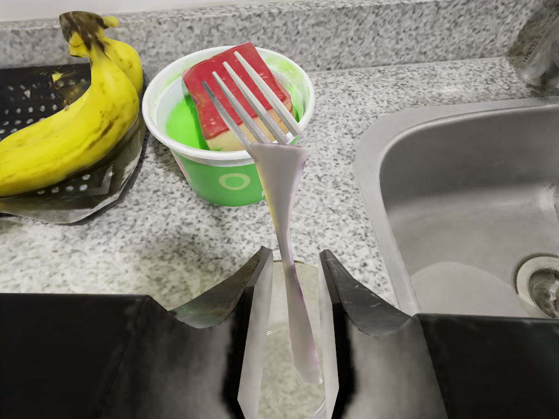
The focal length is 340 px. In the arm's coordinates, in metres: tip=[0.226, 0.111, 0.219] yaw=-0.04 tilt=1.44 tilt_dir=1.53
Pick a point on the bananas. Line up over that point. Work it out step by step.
Bananas: at (57, 160)
Spot straight below the gripper: (288, 332)
Gap right in the picture ≈ -0.222 m
Gap up in the picture ≈ 0.137 m
Picture right, in the arm's axes = (cos(yaw), sin(yaw)) = (cos(-0.04), sin(-0.04)) = (0.999, -0.040)
Picture up, in the arm's axes = (-sin(yaw), cos(yaw)) = (0.040, 0.999)
Move = gap right · picture right + gap up · picture up = -0.222 · (0.999, -0.040) + 0.137 · (0.040, 0.999) = (-0.216, 0.146) m
Target = tip + move = (0.226, 0.111) + (-0.216, 0.146) = (0.010, 0.257) m
Distance to move = √((-0.216)² + 0.146²) = 0.261 m
Already lined up (within 0.02 m)? 0.261 ≥ 0.02, so no
